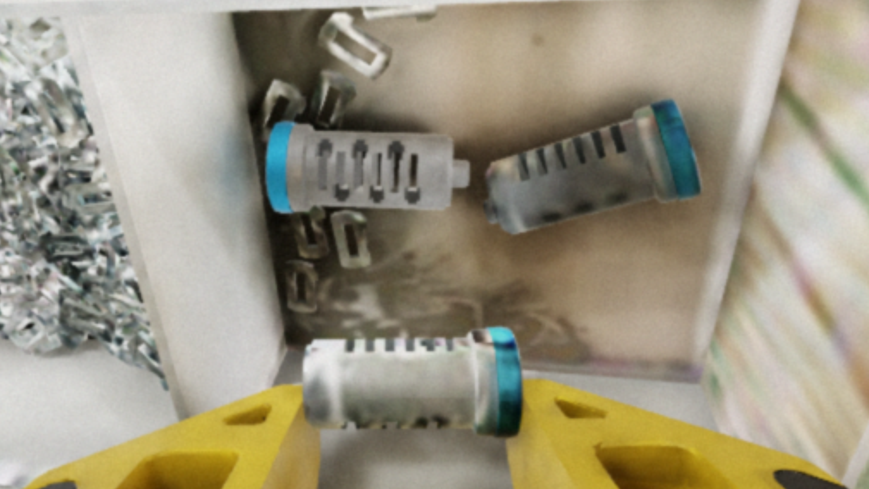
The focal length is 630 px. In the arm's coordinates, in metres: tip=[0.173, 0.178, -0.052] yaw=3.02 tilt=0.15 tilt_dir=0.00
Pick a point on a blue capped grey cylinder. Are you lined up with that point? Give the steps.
Blue capped grey cylinder: pixel (308, 178)
Spot straight below the gripper: (431, 283)
Offset right in the picture ≈ -0.018 m
Offset up in the picture ≈ 0.029 m
Picture right, in the arm's axes = (cos(yaw), sin(yaw)) = (cos(3.02), sin(3.02)) = (-0.993, 0.121)
Picture up, in the arm's axes = (-sin(yaw), cos(yaw)) = (-0.121, -0.993)
Move = offset right × picture right + offset up × picture up = -0.018 × (-0.993, 0.121) + 0.029 × (-0.121, -0.993) = (0.014, -0.031) m
Target = tip + move = (0.173, 0.178) + (0.014, -0.031) = (0.187, 0.147) m
Length of the move = √(0.014² + (-0.031)²) = 0.034 m
Lined up (within 0.02 m)? 0.034 ≥ 0.02, so no
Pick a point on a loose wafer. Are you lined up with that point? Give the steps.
Loose wafer: pixel (341, 18)
Spot straight below the gripper: (431, 283)
Offset right in the picture ≈ -0.013 m
Offset up in the picture ≈ 0.051 m
Picture right, in the arm's axes = (cos(yaw), sin(yaw)) = (cos(3.02), sin(3.02)) = (-0.993, 0.121)
Picture up, in the arm's axes = (-sin(yaw), cos(yaw)) = (-0.121, -0.993)
Move = offset right × picture right + offset up × picture up = -0.013 × (-0.993, 0.121) + 0.051 × (-0.121, -0.993) = (0.007, -0.052) m
Target = tip + move = (0.173, 0.178) + (0.007, -0.052) = (0.180, 0.126) m
Length of the move = √(0.007² + (-0.052)²) = 0.052 m
Lined up (within 0.02 m)? 0.052 ≥ 0.02, so no
